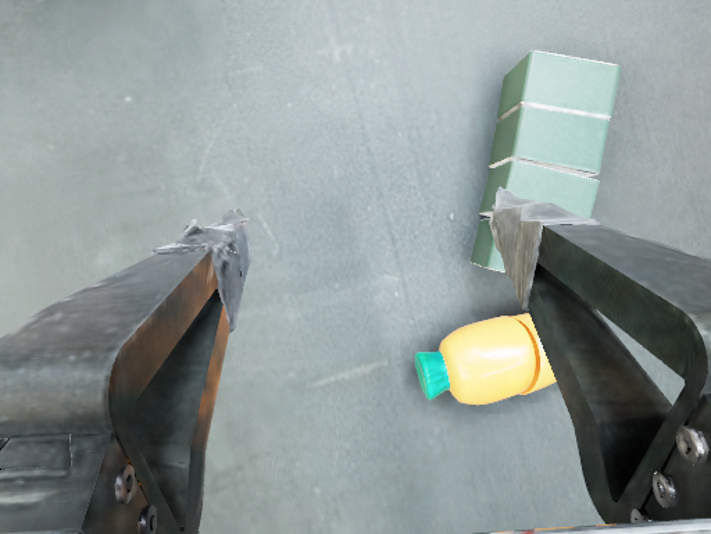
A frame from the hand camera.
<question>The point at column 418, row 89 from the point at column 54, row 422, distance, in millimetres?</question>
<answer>Straight line: 222 mm.</answer>
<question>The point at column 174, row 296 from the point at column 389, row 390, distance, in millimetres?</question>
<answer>Straight line: 185 mm.</answer>
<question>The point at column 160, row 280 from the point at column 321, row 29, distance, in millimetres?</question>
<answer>Straight line: 191 mm.</answer>
